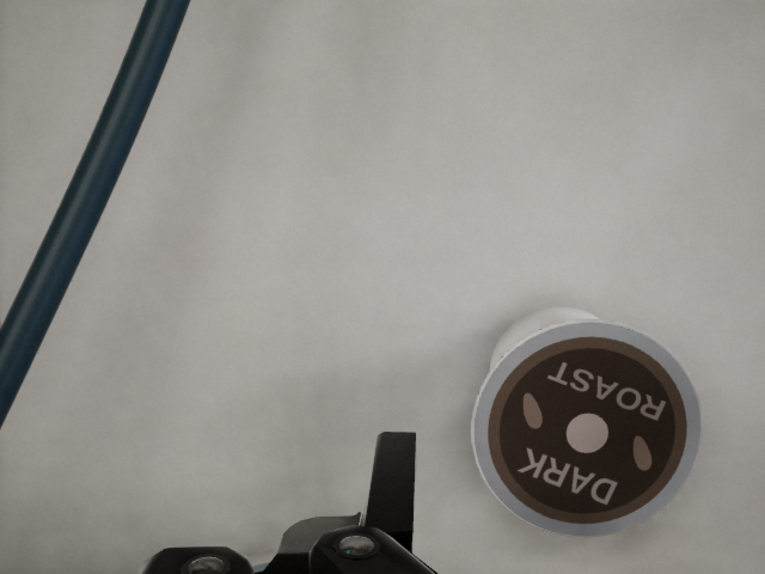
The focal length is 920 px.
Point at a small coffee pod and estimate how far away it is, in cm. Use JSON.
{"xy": [612, 403], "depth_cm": 19.8}
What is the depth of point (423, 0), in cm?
22.7
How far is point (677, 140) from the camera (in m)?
0.231
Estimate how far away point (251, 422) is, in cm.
25.1
